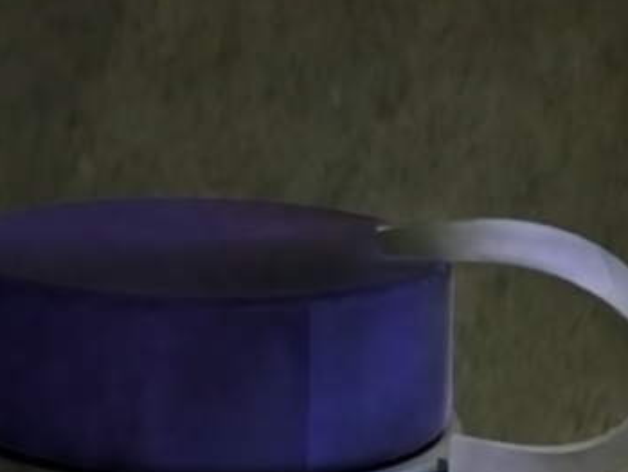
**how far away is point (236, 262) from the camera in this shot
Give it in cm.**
57.0

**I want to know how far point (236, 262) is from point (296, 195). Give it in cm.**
16.7

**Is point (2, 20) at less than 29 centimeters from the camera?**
Nope

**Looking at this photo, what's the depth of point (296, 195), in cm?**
73.6

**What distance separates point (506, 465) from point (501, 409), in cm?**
27.0

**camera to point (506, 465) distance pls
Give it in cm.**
56.5

